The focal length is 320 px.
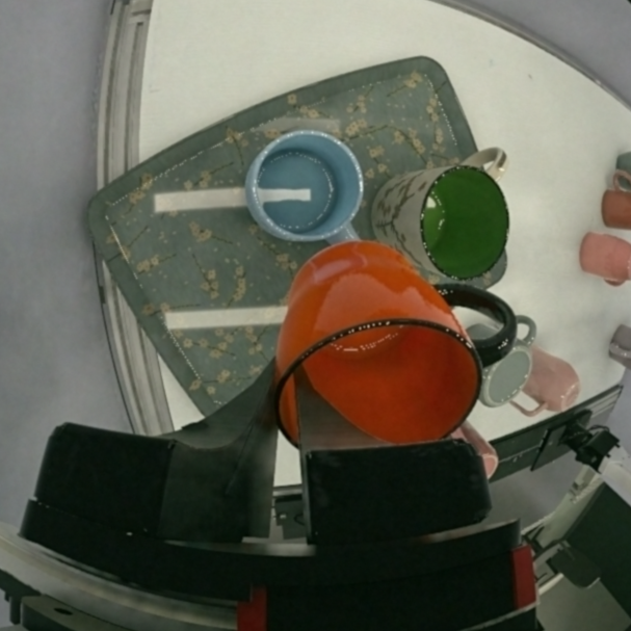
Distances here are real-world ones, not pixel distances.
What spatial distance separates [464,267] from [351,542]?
30.3cm

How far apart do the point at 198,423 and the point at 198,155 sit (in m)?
0.301

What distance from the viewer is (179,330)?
1.123 feet

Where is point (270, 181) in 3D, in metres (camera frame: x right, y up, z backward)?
(-0.045, 0.136, -0.305)

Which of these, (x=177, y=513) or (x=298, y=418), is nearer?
(x=177, y=513)

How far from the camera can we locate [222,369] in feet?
1.207

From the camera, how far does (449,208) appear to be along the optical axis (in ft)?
1.109

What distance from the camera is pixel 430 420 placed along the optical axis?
147 mm

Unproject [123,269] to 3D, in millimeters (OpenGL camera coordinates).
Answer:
(-206, 47, -300)

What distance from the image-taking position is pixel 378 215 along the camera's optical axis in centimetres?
31.3

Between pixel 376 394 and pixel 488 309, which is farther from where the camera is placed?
pixel 376 394

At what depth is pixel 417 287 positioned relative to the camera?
120mm

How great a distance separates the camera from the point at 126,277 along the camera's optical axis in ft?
0.993

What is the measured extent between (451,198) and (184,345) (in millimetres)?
348

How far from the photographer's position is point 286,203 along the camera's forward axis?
0.315m

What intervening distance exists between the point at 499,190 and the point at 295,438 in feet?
0.851

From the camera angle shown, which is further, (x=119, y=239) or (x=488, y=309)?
(x=119, y=239)
